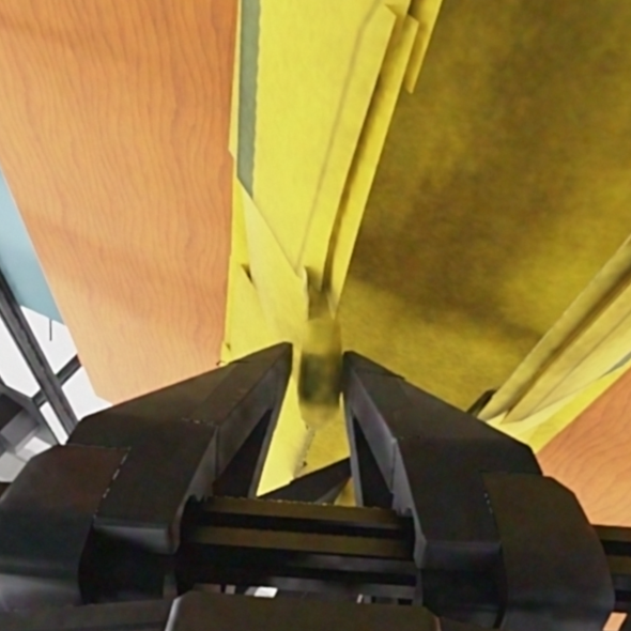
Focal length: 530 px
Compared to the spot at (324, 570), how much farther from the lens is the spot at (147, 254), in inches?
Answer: 7.3 in.
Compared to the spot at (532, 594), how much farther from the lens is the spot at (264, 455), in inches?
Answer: 2.7 in.
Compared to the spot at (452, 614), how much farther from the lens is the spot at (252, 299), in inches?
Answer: 6.3 in.
